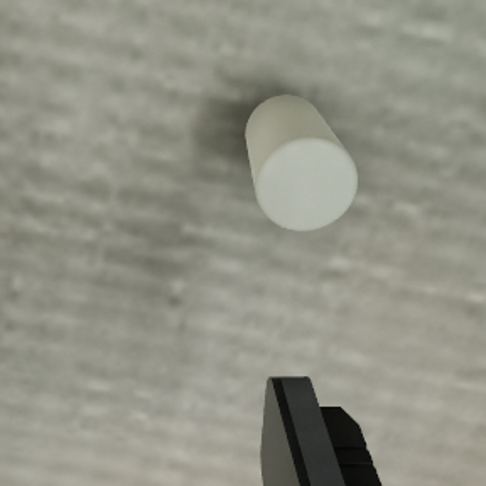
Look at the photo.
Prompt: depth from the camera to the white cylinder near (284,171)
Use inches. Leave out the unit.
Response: 7.4

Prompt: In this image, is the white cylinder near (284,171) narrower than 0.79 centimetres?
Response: No.

